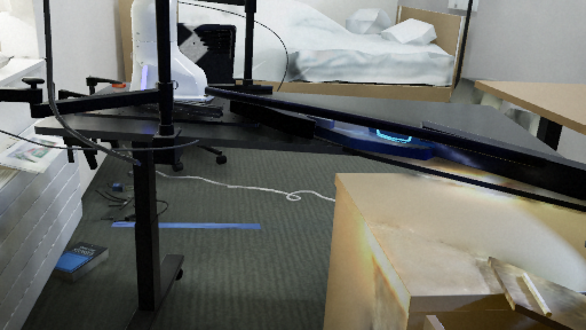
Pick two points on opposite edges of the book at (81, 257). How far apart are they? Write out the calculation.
Real span ≈ 21.0 cm
Edge pixels: (54, 277), (98, 245)
Span in the image = √((98 - 54)² + (277 - 245)²) = 54 px
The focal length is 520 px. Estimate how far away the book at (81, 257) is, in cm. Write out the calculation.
Depth = focal length × real span / span in the image = 520 × 21.0 / 54 = 202.2 cm
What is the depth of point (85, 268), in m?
1.96
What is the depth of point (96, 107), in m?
1.01
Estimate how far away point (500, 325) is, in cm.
66.4
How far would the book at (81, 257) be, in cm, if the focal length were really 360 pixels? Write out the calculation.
Depth = focal length × real span / span in the image = 360 × 21.0 / 54 = 140.0 cm
